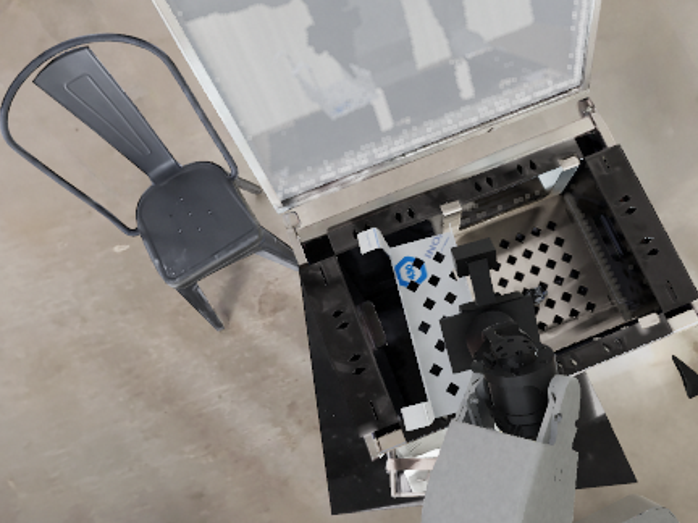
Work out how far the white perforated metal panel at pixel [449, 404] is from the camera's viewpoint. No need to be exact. Looks like 63 centimetres.
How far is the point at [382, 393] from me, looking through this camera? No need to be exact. That's 68 centimetres.
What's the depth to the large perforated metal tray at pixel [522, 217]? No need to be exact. It's about 83 centimetres away.
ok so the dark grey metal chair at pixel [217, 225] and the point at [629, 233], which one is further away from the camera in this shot It would be the dark grey metal chair at pixel [217, 225].
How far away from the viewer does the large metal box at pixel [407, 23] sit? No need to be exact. The depth is 63 centimetres.
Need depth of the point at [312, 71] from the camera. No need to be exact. I'd say 65 centimetres.
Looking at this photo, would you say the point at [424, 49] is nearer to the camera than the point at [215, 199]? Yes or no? yes
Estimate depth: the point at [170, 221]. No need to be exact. 158 centimetres from the camera.
